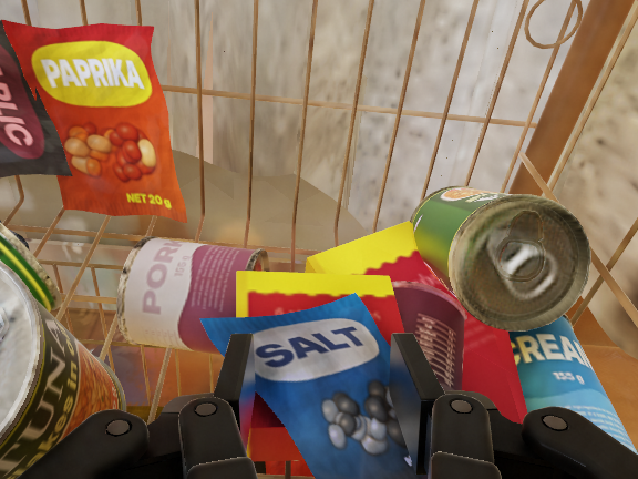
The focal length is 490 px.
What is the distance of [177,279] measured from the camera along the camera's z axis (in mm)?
214

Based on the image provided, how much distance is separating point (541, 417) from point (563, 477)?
0.039 feet

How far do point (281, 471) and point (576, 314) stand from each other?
28.1 cm

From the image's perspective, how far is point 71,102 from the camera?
22.5cm

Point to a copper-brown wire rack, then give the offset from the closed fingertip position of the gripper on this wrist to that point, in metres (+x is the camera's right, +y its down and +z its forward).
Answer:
(556, 119), offset (0.132, -0.106, 0.123)

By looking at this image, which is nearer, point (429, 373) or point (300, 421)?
point (429, 373)

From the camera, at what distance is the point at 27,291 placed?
0.102 meters

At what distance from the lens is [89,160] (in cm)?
22.4

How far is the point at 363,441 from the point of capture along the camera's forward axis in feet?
0.515

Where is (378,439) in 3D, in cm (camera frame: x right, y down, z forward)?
(1.9, 6.4, 15.9)

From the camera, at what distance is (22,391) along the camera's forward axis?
9.2 centimetres

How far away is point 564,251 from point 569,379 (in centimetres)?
5.1

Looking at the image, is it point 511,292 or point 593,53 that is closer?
point 511,292

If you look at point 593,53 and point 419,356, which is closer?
point 419,356

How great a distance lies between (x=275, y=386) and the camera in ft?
0.540

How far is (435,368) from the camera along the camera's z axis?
19.2 cm

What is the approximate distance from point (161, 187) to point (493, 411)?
0.179 m

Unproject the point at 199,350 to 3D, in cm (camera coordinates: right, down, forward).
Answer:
(-5.5, 5.1, 22.5)
